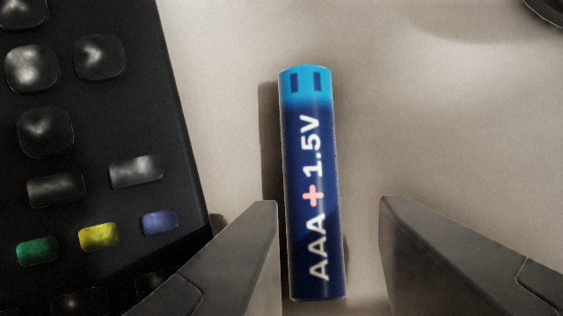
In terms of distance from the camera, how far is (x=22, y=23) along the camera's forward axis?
0.353 feet

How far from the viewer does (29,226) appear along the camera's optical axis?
0.336 ft

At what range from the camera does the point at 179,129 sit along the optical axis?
11.1cm

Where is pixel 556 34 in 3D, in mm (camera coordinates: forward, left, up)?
(133, -59, 27)

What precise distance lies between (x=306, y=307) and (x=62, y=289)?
0.157ft

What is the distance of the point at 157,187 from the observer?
10.8 cm

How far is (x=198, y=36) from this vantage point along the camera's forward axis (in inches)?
5.29

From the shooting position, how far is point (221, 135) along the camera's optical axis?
13.1 centimetres

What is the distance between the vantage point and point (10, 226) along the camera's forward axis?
4.01 inches

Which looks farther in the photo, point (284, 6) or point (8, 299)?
point (284, 6)

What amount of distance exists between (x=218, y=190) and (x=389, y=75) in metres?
0.044

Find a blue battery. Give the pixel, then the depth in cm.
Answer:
(323,202), 11.7 cm

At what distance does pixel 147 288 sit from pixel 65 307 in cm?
1.3

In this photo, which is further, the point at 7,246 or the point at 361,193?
the point at 361,193

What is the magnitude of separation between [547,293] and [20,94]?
8.7 centimetres

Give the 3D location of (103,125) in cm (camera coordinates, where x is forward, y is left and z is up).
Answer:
(10.8, 3.1, 0.6)

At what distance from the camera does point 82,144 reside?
0.351 ft
